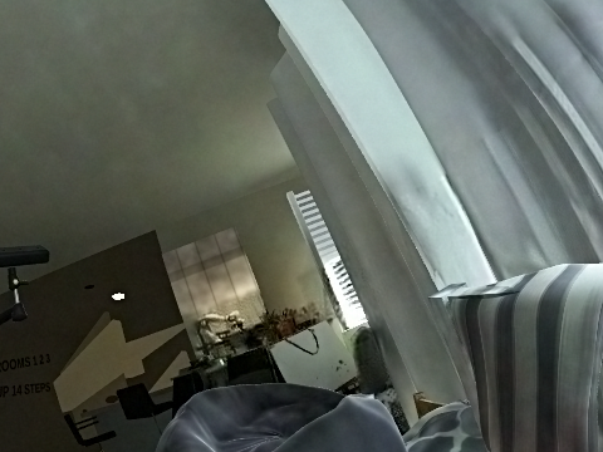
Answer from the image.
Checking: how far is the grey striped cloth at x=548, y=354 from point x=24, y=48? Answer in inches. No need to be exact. Approximately 72 inches
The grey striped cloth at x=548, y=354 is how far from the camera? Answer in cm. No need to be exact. Approximately 16 centimetres
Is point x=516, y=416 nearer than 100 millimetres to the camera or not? No
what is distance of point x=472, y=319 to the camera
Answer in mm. Approximately 261 millimetres
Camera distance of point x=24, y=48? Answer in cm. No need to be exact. Approximately 115 centimetres
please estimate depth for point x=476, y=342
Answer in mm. Approximately 258 millimetres
